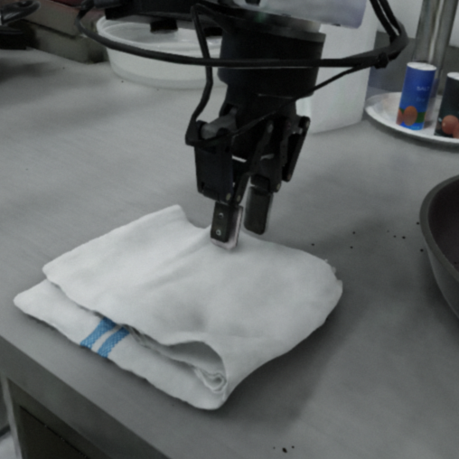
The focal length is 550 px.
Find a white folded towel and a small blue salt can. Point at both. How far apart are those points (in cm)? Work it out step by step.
White folded towel: at (223, 305), depth ≈ 36.8 cm
Small blue salt can: at (416, 111), depth ≈ 78.6 cm
Gap across the image ≈ 30.7 cm
Depth gap = 78.6 - 36.8 = 41.8 cm
Total distance = √(gap across the image² + depth gap²) = √(30.7² + 41.8²) = 51.9 cm
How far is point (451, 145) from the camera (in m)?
0.756
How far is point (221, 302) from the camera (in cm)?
37.1
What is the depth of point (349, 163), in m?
0.674
